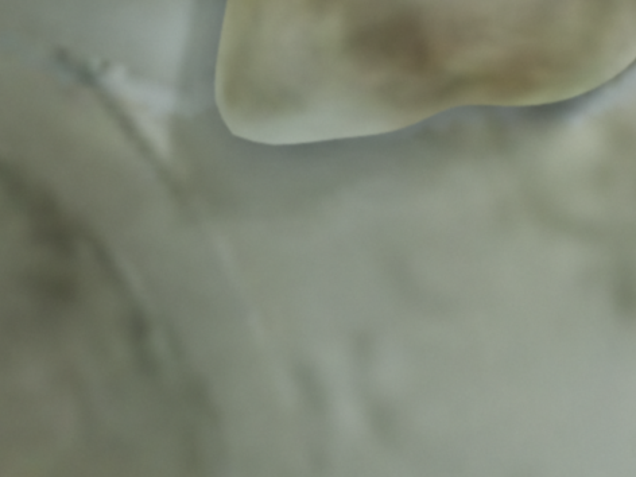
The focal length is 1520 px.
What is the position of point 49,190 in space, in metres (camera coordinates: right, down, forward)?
(-0.033, -0.006, 0.186)

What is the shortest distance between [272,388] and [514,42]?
5.2 cm

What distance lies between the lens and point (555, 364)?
18.7 centimetres

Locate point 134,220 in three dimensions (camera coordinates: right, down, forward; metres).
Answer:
(-0.022, -0.002, 0.186)

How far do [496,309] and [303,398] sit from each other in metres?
0.026

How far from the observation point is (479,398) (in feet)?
0.612

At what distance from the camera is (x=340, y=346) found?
7.35 inches

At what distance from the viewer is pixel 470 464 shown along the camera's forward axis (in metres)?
0.186

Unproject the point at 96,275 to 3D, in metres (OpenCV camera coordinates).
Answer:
(-0.027, 0.004, 0.186)

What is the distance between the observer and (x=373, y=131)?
17.9cm

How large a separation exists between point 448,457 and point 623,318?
0.028 metres

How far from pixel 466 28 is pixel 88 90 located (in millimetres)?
49

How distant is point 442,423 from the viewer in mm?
187

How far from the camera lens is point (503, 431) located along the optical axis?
0.187m

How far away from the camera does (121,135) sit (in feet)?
0.611

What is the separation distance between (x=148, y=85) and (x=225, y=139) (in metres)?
0.011

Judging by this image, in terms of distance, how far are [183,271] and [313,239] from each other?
0.64 inches

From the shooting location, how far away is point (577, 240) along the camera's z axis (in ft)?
0.618
